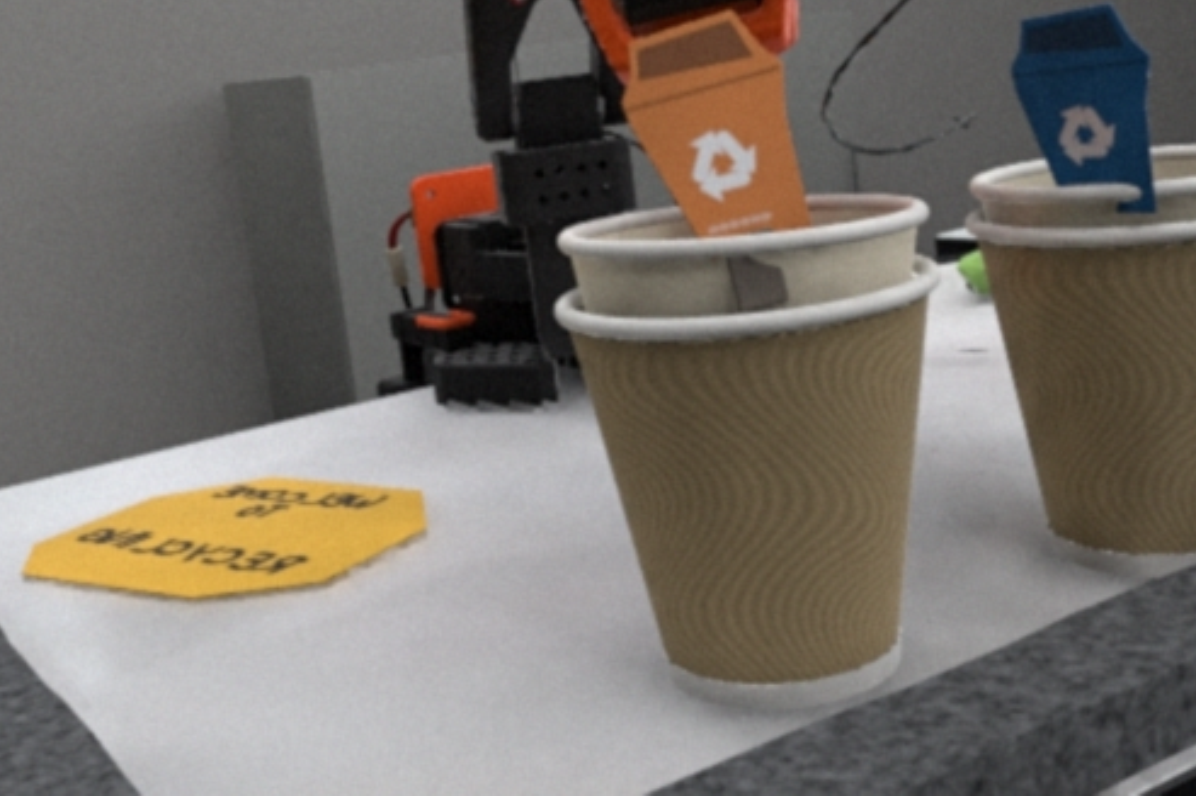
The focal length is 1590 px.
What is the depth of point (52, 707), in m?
0.342
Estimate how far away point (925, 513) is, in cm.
45.8
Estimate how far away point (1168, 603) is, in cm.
32.6
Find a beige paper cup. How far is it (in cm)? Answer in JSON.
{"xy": [767, 598], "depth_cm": 33.1}
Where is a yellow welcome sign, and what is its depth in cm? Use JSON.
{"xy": [158, 542], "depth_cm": 51.2}
